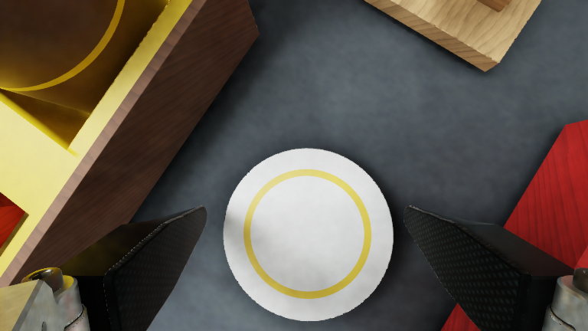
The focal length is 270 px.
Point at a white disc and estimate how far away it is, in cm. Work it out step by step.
Position in the image: (302, 208)
Edges: (308, 148), (308, 321)
Apparent span = 321 - 148 = 173 px
Real span ~ 7.2 cm
Distance from the camera = focal length * real span / apparent span = 270 * 7.2 / 173 = 11.2 cm
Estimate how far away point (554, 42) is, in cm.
13.3
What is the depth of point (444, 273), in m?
0.083
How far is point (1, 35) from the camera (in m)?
0.062
